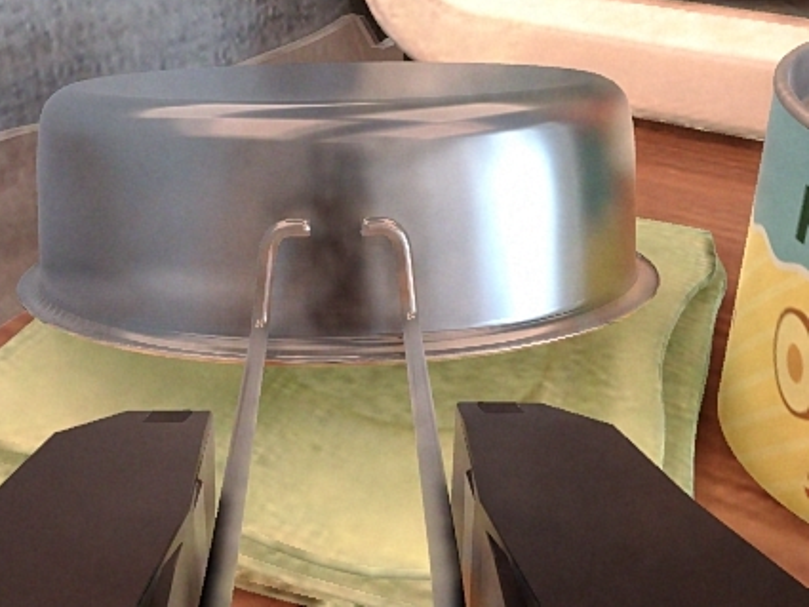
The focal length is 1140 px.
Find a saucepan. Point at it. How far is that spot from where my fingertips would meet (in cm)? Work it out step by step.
Where the fingertips would meet: at (332, 506), depth: about 9.2 cm
Saucepan: at (453, 227), depth: about 13.5 cm
Forward = object depth - fingertip depth = 13.5 - 9.2 = 4.3 cm
Right of the fingertips: about 1.5 cm
Down from the fingertips: about -2.3 cm
Total distance = sqrt(forward^2 + right^2 + down^2) = sqrt(4.3^2 + 1.5^2 + (-2.3)^2) = 5.1 cm
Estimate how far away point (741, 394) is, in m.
0.17
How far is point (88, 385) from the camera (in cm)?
17.4
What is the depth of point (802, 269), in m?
0.15
